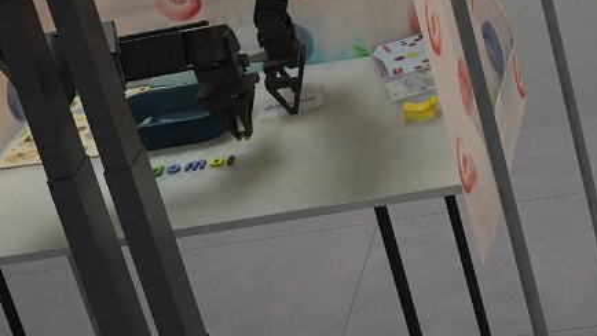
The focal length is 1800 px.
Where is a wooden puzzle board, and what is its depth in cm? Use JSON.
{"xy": [26, 163], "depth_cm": 335.6}
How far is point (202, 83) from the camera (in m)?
3.052
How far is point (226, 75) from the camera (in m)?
3.041
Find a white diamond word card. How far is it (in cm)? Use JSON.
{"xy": [310, 101], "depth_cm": 329.1}
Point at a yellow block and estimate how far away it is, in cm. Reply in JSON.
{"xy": [428, 108], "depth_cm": 308.7}
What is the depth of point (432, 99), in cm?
309.7
